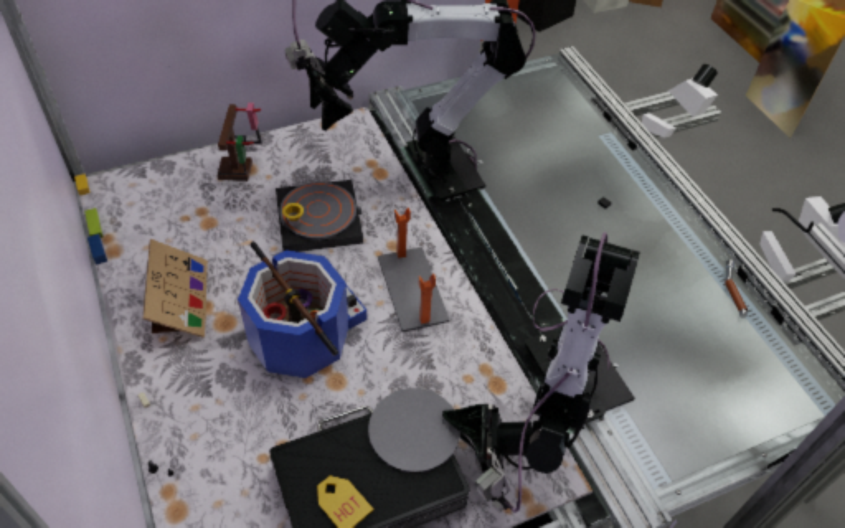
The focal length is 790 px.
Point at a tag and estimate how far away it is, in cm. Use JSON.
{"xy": [352, 510], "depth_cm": 128.7}
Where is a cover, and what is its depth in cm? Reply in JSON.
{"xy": [418, 428], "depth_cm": 138.3}
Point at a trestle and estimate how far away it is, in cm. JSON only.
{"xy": [418, 307], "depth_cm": 162.1}
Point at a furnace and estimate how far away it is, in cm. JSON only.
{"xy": [286, 339], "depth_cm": 141.7}
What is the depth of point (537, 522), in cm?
140.3
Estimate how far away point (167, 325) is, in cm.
151.7
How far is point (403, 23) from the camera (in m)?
1.517
